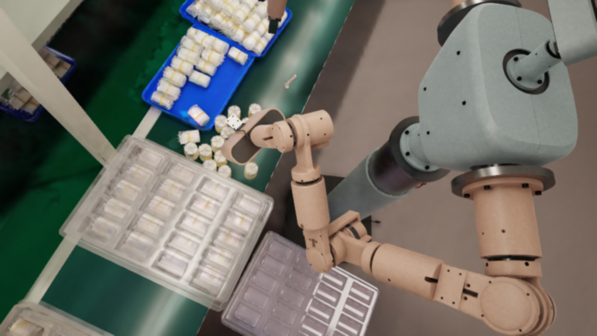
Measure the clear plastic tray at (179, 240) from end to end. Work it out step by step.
True span ≈ 43.8 cm
Opposite edges: (91, 183), (248, 259)
Span in the image = √((248 - 91)² + (259 - 183)²) = 174 px
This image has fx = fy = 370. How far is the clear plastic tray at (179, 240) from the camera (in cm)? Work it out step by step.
Depth = focal length × true span / span in the image = 370 × 43.8 / 174 = 93.1 cm
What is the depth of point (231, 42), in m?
1.279
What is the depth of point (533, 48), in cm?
66.0
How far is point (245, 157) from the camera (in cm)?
79.8
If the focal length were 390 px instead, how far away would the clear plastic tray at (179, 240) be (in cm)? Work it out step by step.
Depth = focal length × true span / span in the image = 390 × 43.8 / 174 = 98.2 cm
